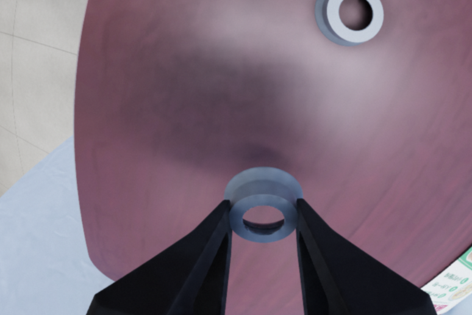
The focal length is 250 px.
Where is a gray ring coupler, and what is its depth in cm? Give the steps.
Position in the image: (271, 188)
Edges: (229, 204), (296, 204)
Span in the image = 296 - 229 = 67 px
Physical span ≈ 2.8 cm
Depth = focal length · physical span / span in the image = 250 · 2.8 / 67 = 10.4 cm
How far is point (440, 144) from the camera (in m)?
0.158
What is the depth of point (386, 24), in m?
0.124
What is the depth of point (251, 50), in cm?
13.5
